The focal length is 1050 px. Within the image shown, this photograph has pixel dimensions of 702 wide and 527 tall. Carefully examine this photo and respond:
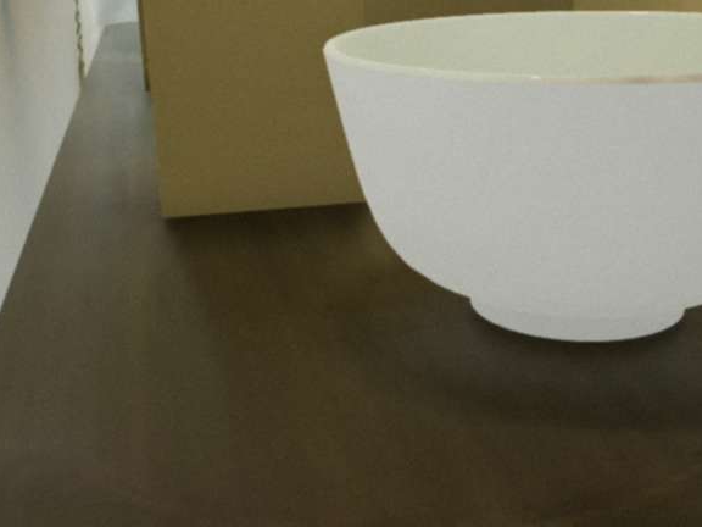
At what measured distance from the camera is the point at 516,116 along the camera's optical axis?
18.1 cm

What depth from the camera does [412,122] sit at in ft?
0.64

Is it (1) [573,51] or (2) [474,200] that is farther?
(1) [573,51]

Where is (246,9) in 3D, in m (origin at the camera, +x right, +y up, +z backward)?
(-0.031, 0.075, -0.307)

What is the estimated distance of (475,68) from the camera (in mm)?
276

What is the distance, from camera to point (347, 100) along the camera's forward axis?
0.21 m

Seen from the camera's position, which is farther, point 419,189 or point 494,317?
point 494,317

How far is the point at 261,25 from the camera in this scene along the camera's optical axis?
12.18 inches

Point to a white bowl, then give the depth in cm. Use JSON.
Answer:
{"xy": [686, 165], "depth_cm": 18.1}

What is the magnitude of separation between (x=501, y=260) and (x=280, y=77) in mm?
138

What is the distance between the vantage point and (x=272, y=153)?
1.057ft

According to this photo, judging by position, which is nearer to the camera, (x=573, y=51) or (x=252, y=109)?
(x=573, y=51)

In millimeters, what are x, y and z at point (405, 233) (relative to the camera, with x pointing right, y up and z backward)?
(11, 6, -214)

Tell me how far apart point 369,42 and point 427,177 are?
0.221ft

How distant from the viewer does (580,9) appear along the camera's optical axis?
0.33m

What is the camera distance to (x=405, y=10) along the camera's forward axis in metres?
0.32

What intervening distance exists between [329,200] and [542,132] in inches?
6.12
